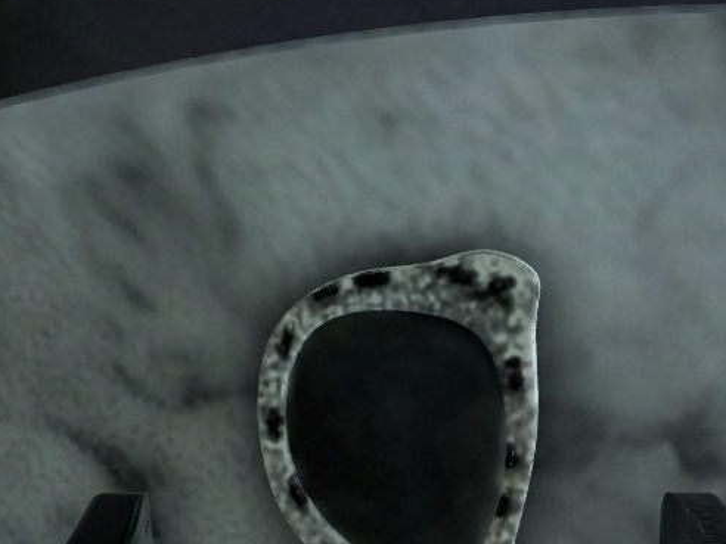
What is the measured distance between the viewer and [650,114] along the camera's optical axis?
0.169m

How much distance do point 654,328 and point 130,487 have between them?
3.64 inches

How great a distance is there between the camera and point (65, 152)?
167 millimetres

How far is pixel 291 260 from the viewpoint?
6.74 inches

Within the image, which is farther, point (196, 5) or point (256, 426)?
point (196, 5)

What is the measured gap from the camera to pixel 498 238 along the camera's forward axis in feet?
0.564

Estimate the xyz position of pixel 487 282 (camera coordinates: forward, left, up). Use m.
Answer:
(0.161, -0.019, -0.002)

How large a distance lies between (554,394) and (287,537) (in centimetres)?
5.2

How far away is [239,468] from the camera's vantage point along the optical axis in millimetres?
178

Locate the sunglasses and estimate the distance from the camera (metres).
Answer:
(382,478), 0.162 metres

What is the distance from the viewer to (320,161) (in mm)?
168

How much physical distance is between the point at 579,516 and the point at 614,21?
3.27 inches

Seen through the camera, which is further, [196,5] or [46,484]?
[196,5]

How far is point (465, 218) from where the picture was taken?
0.561ft

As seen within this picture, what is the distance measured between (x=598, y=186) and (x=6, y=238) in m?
0.096

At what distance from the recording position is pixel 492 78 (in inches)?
6.57

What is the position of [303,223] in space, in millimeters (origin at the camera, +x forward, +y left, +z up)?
(170, 10, 8)

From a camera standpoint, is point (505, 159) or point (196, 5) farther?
point (196, 5)
